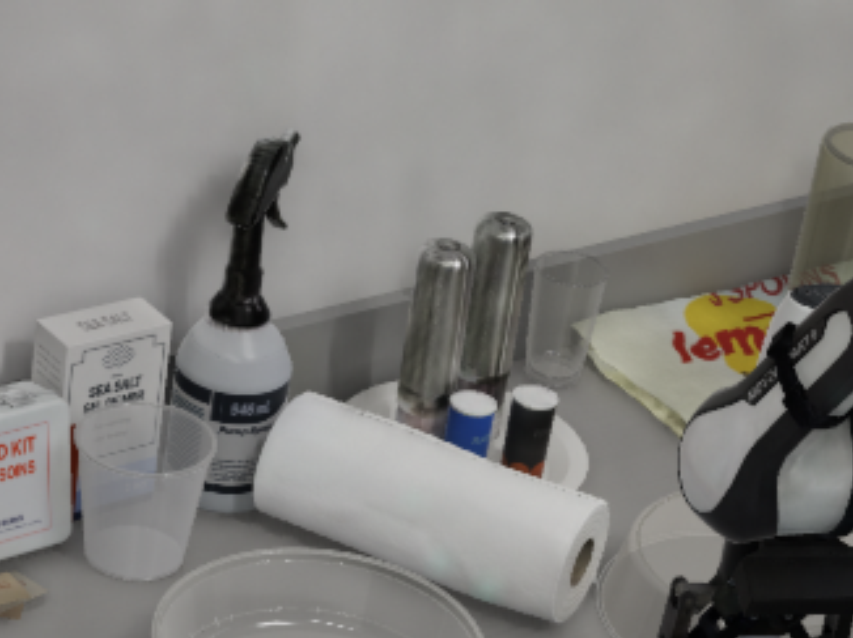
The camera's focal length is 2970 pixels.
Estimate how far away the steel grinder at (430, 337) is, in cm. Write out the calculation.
Actual span ~ 4.9 cm
Opposite edges: (405, 333), (462, 342)
Span in pixels = sqrt((462 - 405)**2 + (342 - 333)**2) = 58 px
Distance = focal length * actual span / span in pixels = 2970 * 4.9 / 58 = 250.9 cm
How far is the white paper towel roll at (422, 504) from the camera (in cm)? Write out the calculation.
Actual span ~ 29.5 cm
Opposite edges: (264, 444), (599, 571)
Span in pixels = sqrt((599 - 264)**2 + (571 - 444)**2) = 358 px
Distance = focal length * actual span / span in pixels = 2970 * 29.5 / 358 = 244.7 cm
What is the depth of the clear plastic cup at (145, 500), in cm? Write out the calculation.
Actual span ~ 14.7 cm
Opposite edges: (145, 400), (145, 579)
Span in pixels = 579 - 400 = 179 px
Distance = focal length * actual span / span in pixels = 2970 * 14.7 / 179 = 243.9 cm
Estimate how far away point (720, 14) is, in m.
2.775
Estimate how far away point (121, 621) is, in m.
2.342
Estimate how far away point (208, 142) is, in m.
2.441
